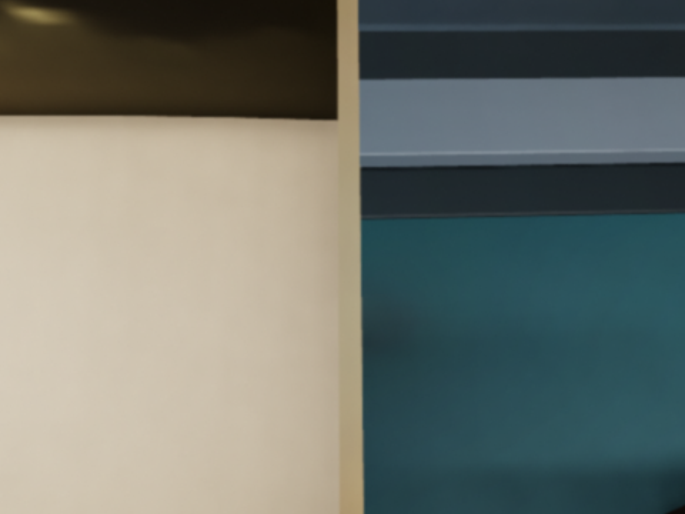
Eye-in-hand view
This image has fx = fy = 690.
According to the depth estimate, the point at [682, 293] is 0.495 m from the camera.
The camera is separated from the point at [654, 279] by 0.502 m.
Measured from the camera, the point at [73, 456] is 0.156 m away.
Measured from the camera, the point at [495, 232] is 0.523 m away.
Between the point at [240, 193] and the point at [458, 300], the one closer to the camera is the point at [240, 193].
